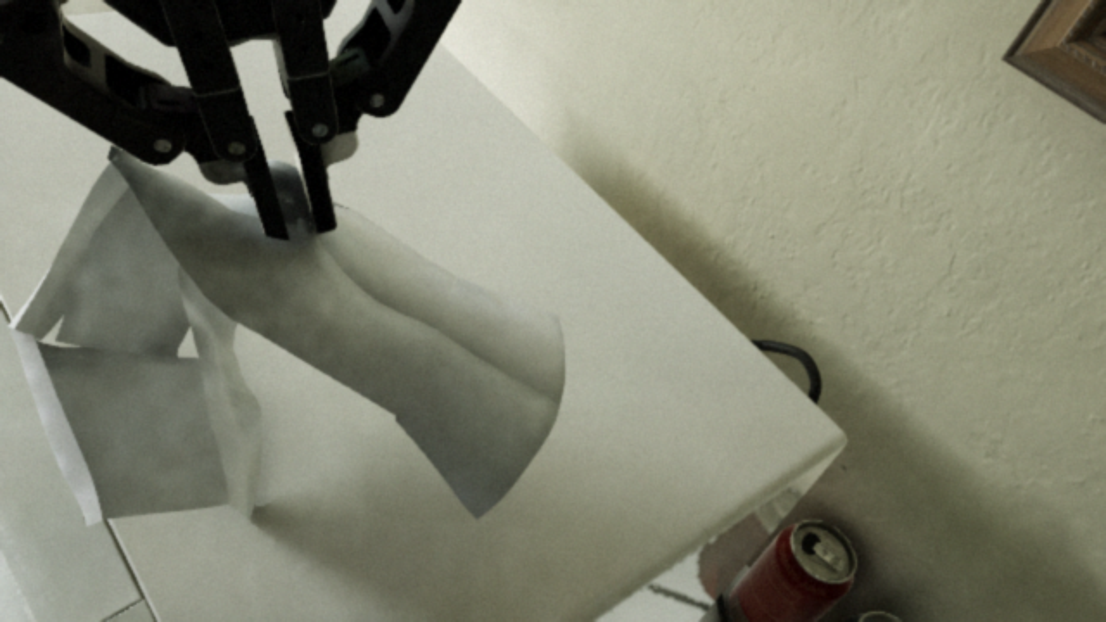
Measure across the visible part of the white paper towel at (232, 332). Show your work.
Actual size ≈ 18.8 cm
Opposite edges: (14, 337), (559, 325)
Size in pixels = √((559 − 14)² + (337 − 325)²) = 545 px
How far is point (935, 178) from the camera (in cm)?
54.2
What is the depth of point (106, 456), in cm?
28.0
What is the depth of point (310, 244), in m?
0.282
